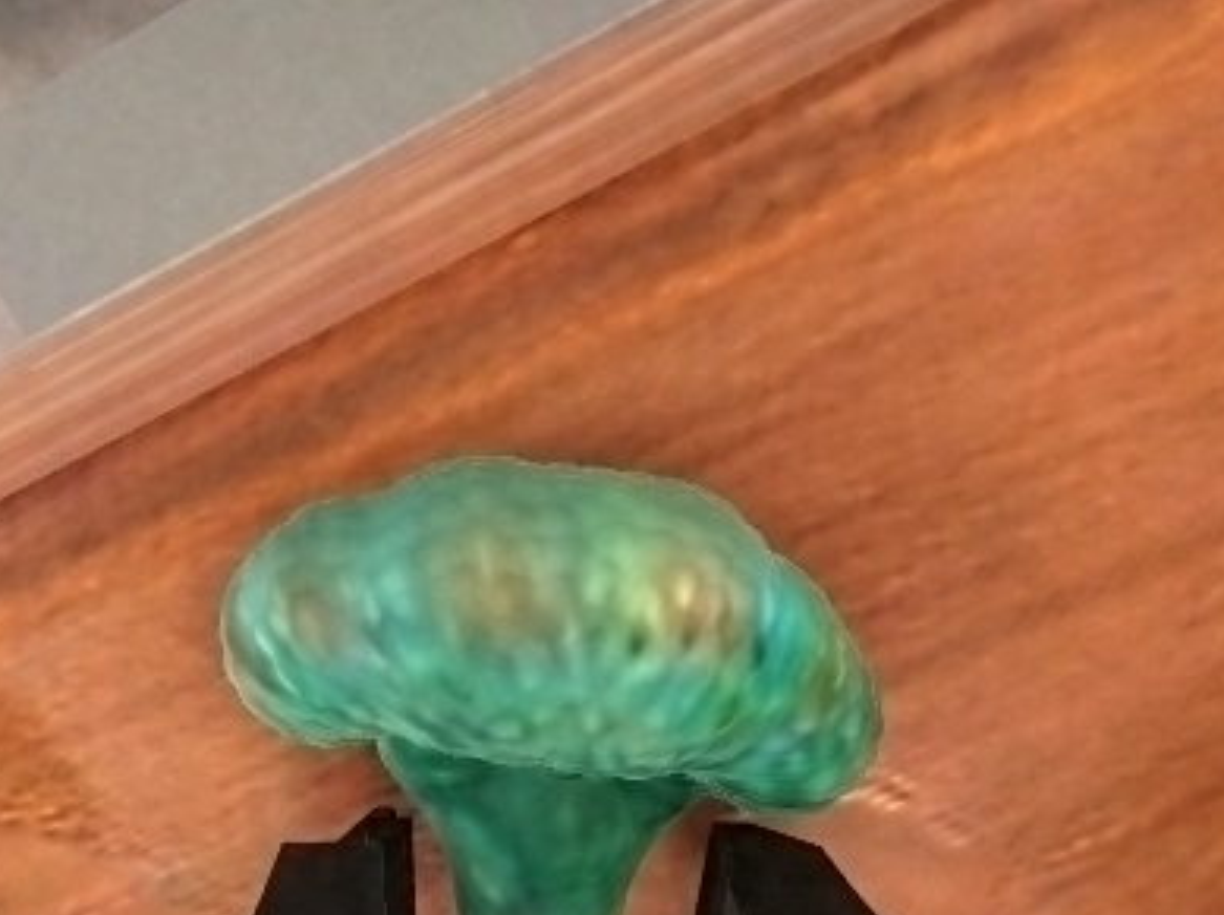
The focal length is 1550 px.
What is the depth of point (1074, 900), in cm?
17.2
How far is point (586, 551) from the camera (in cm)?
12.1
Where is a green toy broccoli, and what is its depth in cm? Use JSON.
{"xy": [473, 589], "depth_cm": 12.0}
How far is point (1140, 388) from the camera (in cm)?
14.7
